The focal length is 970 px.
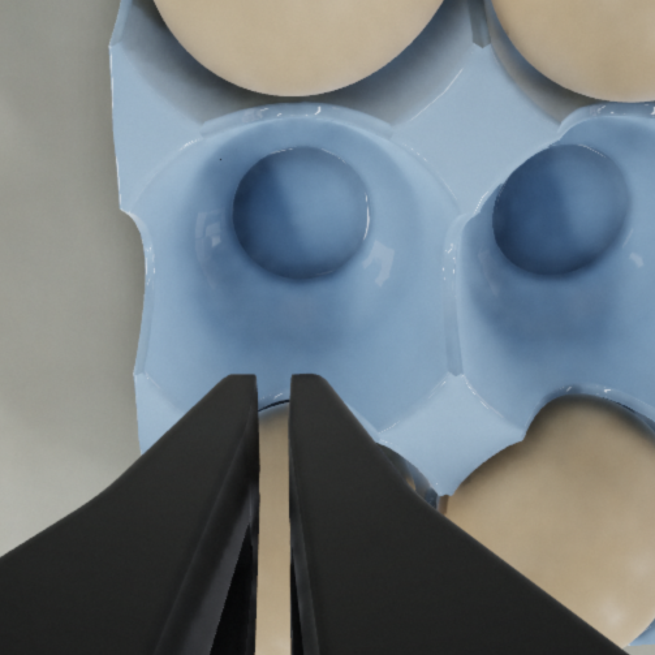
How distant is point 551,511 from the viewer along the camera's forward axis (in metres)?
0.147

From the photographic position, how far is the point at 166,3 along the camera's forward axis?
4.68 inches

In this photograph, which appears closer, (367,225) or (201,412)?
(201,412)

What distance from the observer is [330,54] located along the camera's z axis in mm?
116

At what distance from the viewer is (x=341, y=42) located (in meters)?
0.114

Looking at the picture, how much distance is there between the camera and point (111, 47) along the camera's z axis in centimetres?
12.4

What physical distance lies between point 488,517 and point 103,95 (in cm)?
9.2

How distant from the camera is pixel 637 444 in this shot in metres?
0.156

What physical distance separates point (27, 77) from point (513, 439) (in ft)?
0.318

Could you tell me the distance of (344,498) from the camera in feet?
0.192

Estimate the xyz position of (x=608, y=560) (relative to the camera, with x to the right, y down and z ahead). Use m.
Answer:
(0.042, 0.035, 0.145)

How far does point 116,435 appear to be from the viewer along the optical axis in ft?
0.611

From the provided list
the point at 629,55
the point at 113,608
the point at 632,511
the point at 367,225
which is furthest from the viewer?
the point at 367,225

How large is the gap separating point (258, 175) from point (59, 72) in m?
0.036

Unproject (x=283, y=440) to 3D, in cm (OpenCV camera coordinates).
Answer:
(-0.7, 1.8, 15.4)

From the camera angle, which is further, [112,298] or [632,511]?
[112,298]

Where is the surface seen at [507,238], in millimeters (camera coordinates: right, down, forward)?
(32, -16, 172)

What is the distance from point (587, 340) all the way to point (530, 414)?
23 millimetres

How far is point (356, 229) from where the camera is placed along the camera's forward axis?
0.170 meters

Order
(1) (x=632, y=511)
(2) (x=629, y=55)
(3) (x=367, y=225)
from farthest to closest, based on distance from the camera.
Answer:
(3) (x=367, y=225)
(1) (x=632, y=511)
(2) (x=629, y=55)

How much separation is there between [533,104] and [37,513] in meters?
0.125

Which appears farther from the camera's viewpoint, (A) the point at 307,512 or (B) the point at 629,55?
(B) the point at 629,55

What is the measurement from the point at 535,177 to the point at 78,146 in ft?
0.256
